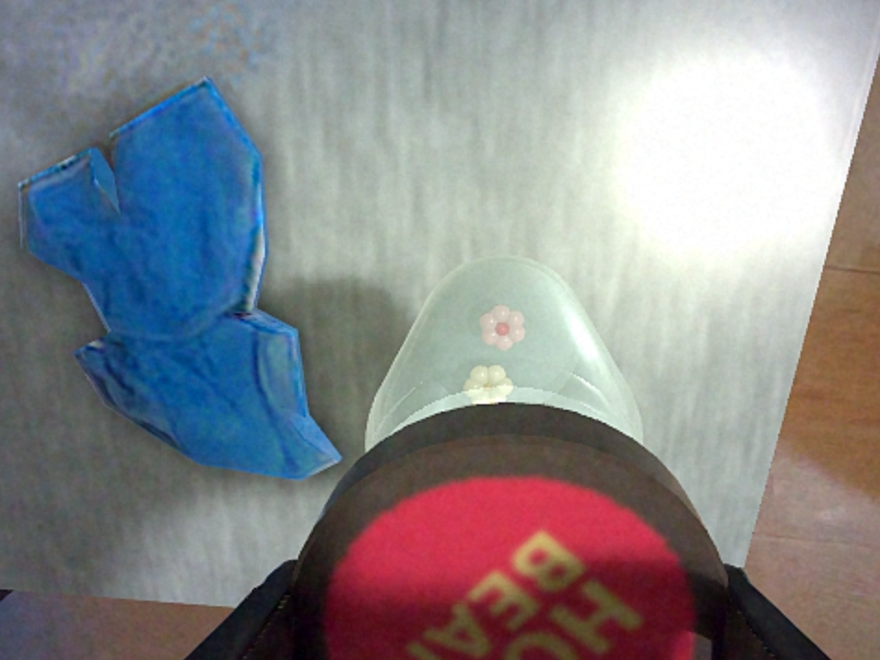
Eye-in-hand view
how far is the blue cloth at x=188, y=295 off the gripper centerline, left or right? Answer in inches. Number only. Use signs: + is right.
-5.0
Depth of the blue cloth at x=188, y=295 from the viewer? Answer in inches. Number only.
8.4
